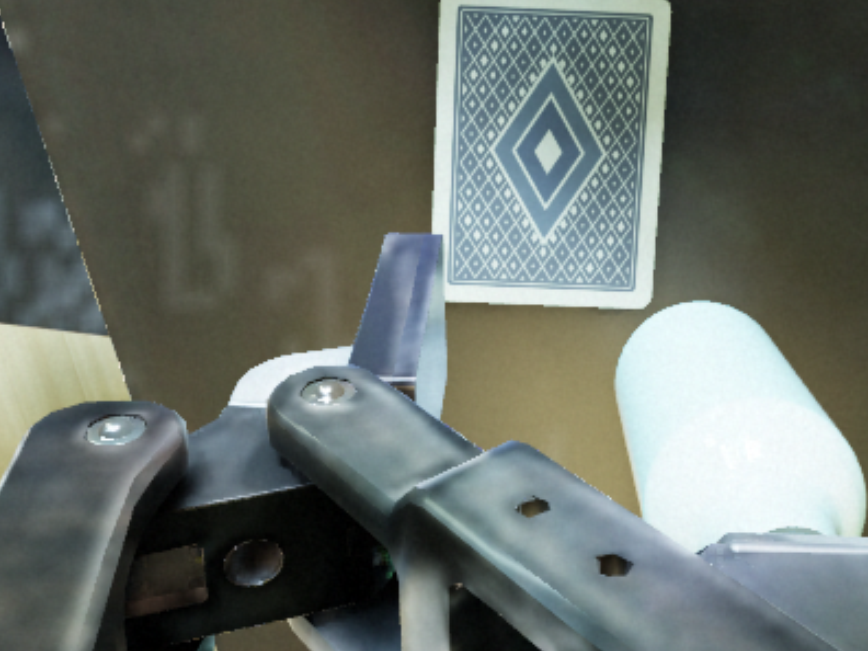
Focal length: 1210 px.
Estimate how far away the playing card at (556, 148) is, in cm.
33.9
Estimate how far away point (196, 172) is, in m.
0.340
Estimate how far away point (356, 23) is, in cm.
33.4
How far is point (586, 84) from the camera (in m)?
0.336
